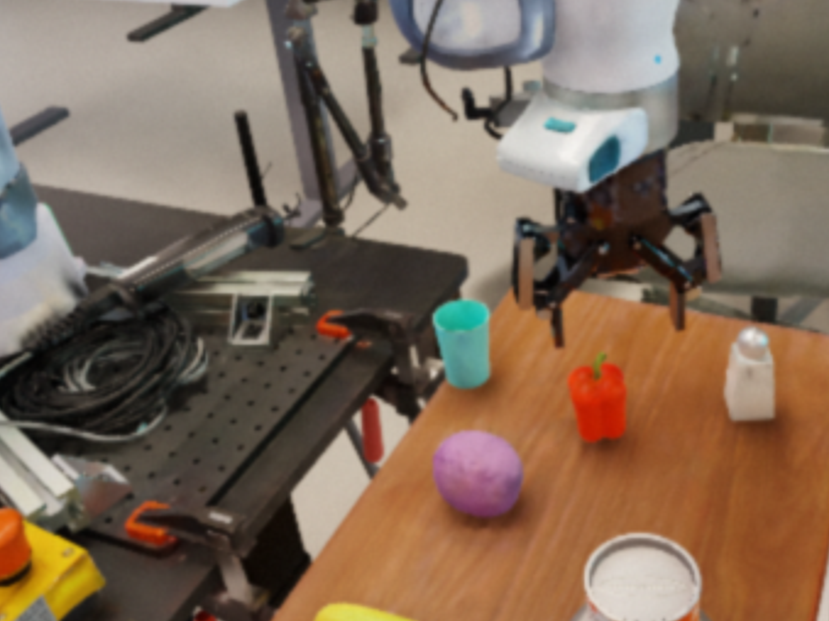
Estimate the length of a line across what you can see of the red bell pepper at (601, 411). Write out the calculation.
True size ≈ 6.2 cm
Edge pixels: (592, 364), (607, 437)
Size in pixels = √((607 − 592)² + (437 − 364)²) = 75 px
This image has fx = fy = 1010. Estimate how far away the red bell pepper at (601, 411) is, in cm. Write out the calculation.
Depth = focal length × true size ÷ size in pixels = 1010 × 6.2 ÷ 75 = 83.5 cm
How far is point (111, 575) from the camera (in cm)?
74.6
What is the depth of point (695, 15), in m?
1.794
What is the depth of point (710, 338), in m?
0.926
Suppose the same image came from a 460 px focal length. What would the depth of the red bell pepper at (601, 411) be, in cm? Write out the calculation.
Depth = focal length × true size ÷ size in pixels = 460 × 6.2 ÷ 75 = 38.0 cm
